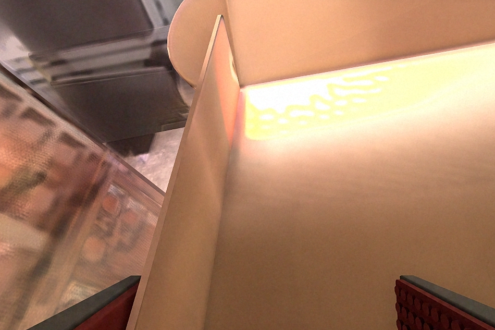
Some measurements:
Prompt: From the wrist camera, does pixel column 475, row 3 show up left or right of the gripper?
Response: right

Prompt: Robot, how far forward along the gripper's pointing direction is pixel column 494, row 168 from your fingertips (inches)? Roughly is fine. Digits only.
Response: 2

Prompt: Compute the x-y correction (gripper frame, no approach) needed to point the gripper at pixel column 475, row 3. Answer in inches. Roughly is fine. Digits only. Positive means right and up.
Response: (+6, +7)

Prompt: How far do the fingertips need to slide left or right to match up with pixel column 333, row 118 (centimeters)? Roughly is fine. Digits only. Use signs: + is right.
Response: +5

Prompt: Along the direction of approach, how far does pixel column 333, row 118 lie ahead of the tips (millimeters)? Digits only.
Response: 95

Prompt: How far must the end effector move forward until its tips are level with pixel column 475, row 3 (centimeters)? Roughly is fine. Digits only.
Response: 8

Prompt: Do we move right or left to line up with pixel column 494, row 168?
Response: right

